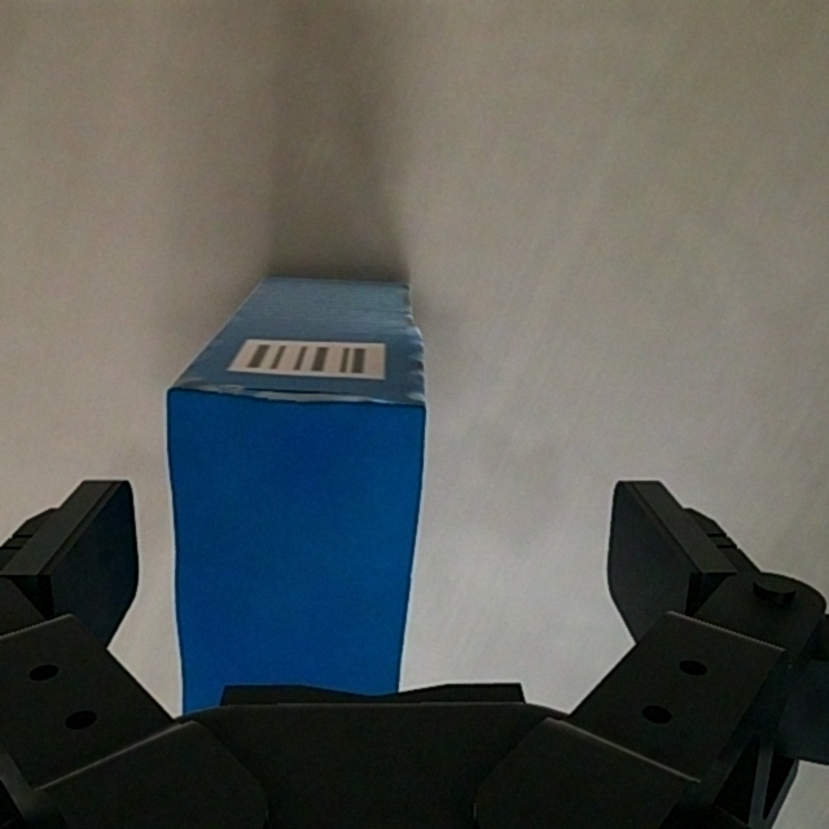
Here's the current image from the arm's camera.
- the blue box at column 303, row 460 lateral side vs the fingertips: Left.
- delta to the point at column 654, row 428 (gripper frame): Right: 0.102 m, then down: 0.033 m, then forward: 0.153 m.
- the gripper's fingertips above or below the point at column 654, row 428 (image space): Below.
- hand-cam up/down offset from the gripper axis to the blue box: Up: 0.007 m.
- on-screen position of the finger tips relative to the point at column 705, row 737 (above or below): Above.
